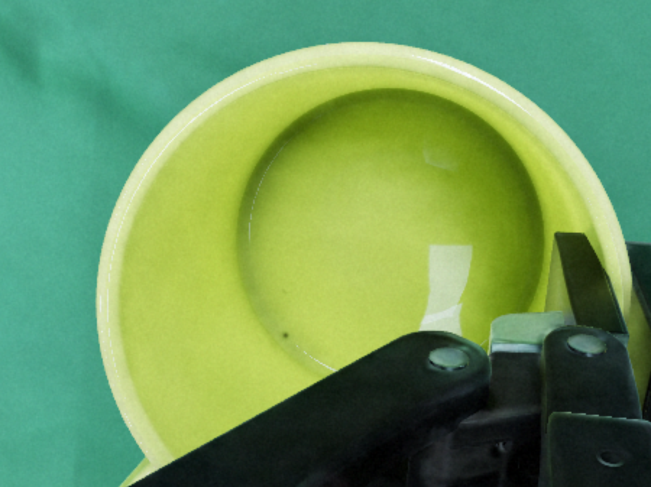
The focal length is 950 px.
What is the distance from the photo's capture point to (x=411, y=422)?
0.352 ft

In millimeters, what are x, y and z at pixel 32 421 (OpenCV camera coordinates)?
(-87, 53, 292)

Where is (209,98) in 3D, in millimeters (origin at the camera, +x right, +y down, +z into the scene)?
(-18, -22, 149)

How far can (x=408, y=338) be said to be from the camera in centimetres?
12.2

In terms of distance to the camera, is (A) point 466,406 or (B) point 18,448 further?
(B) point 18,448

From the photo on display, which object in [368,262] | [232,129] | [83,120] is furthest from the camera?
[83,120]

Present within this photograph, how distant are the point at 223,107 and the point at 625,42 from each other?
0.501ft

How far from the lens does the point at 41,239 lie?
289 millimetres

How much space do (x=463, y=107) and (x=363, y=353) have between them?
66mm

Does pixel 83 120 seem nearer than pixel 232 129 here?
No

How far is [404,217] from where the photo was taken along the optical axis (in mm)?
232

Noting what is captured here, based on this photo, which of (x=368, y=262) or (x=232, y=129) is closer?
(x=232, y=129)

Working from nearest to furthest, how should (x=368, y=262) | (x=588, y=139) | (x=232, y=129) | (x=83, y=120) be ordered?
(x=232, y=129), (x=368, y=262), (x=588, y=139), (x=83, y=120)

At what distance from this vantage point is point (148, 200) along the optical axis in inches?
6.14

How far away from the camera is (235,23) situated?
271 millimetres

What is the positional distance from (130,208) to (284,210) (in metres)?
0.087

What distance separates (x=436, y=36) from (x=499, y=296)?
0.257 feet

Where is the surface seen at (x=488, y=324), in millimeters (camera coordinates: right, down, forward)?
(41, 20, 236)

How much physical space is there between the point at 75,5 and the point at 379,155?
4.11 inches

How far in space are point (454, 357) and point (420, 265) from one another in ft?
0.379

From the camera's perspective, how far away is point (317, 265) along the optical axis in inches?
9.32

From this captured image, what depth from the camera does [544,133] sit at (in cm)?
14.3

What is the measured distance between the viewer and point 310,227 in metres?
0.236
